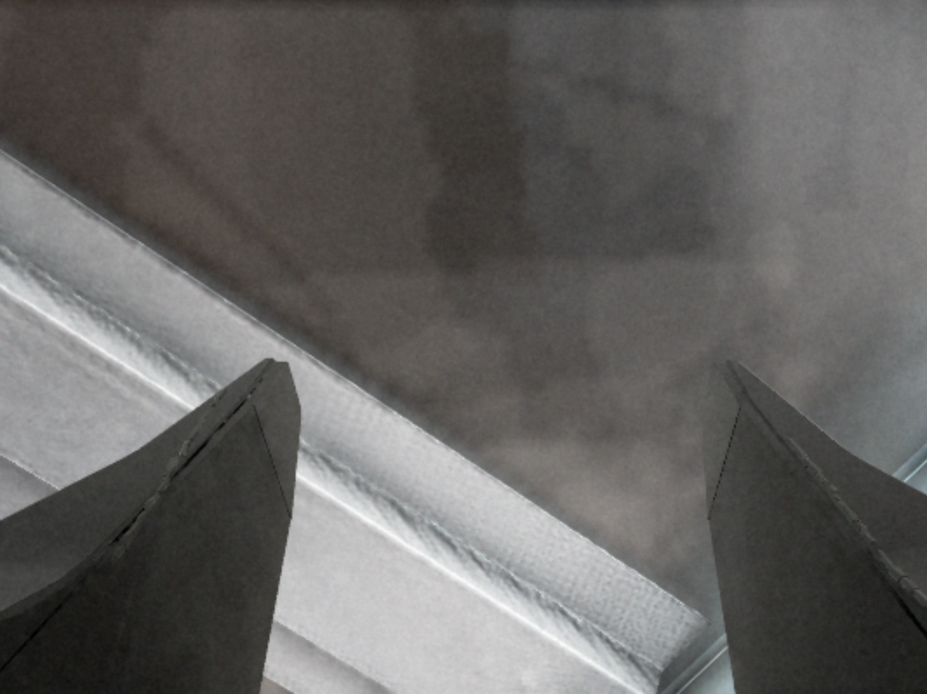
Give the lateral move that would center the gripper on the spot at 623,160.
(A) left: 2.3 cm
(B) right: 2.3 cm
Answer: (B) right: 2.3 cm
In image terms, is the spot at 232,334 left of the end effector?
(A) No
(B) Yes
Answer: (B) Yes
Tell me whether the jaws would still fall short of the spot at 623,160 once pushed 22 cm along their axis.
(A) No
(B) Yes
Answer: (A) No
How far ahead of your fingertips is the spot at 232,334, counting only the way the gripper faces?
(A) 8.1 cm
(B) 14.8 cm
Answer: (A) 8.1 cm
